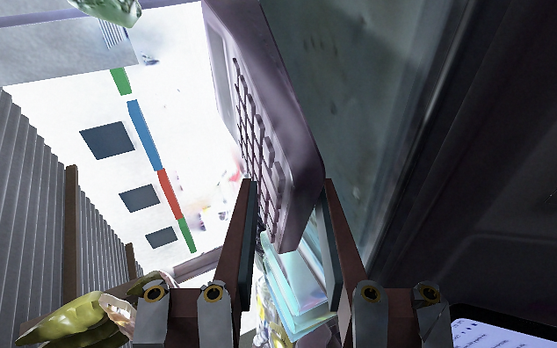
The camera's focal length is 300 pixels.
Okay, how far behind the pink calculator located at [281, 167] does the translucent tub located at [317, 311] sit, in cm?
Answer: About 41.7 centimeters
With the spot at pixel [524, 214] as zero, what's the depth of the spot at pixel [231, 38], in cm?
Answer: About 3.0 centimeters
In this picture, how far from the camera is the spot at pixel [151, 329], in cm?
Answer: About 8.3 centimeters
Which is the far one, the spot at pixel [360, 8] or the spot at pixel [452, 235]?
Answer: The spot at pixel [452, 235]
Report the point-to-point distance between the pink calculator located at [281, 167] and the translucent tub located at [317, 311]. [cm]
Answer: About 49.6 centimeters
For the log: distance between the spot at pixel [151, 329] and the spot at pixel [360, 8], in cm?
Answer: About 13.0 centimeters
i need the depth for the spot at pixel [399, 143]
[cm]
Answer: About 12.0 centimeters
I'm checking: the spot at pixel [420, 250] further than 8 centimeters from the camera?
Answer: Yes
